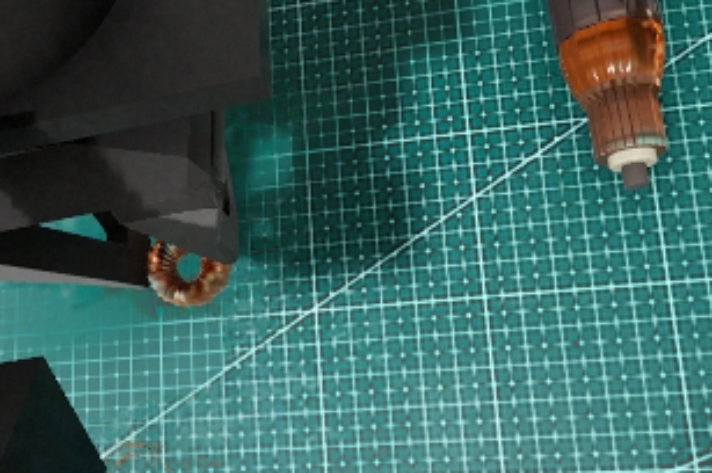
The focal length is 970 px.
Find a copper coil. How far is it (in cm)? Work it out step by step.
Position in the image: (216, 279)
Edge pixels: (146, 264), (222, 291)
Apparent span = √((222 - 146)² + (291 - 264)²) = 81 px
Actual span ≈ 2.1 cm
Depth = focal length × actual span / apparent span = 970 × 2.1 / 81 = 25.1 cm
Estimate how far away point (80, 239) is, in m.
0.218
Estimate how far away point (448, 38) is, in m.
0.298
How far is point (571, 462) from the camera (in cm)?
26.3
